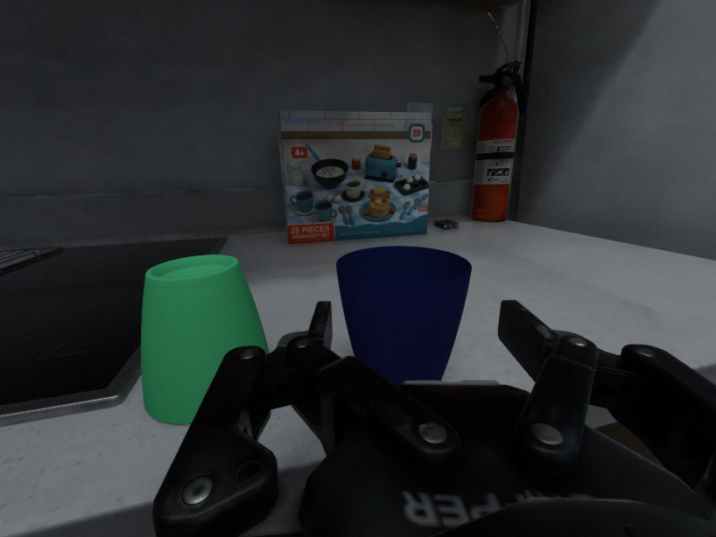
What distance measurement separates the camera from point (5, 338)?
0.816 feet

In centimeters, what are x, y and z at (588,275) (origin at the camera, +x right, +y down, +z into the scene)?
(28.2, 0.6, 38.9)

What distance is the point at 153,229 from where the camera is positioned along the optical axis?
64.7 centimetres

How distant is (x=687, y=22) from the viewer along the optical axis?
18.80 inches

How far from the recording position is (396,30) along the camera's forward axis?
0.68 metres

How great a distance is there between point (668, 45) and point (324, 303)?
0.74 m

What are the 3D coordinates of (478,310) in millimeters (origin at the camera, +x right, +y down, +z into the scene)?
(115, 38, 303)

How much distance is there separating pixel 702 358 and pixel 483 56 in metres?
0.80

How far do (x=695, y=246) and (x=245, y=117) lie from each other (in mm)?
855

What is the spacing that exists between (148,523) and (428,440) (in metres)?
0.14

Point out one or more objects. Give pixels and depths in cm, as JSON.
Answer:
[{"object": "fire extinguisher", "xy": [490, 140], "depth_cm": 71.3}, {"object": "toy kitchen set box", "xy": [337, 164], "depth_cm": 55.7}, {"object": "metal wire rack", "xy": [10, 251], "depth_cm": 53.2}]

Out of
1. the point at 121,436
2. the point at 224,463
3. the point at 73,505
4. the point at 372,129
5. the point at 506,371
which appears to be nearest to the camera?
the point at 224,463

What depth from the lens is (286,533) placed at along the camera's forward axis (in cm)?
6.5

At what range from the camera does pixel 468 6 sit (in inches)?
27.15

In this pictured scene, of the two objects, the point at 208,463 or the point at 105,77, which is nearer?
the point at 208,463

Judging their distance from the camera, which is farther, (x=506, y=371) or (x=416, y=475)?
(x=506, y=371)

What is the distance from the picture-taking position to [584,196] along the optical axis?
67.3 centimetres

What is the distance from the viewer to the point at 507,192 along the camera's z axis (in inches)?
29.55
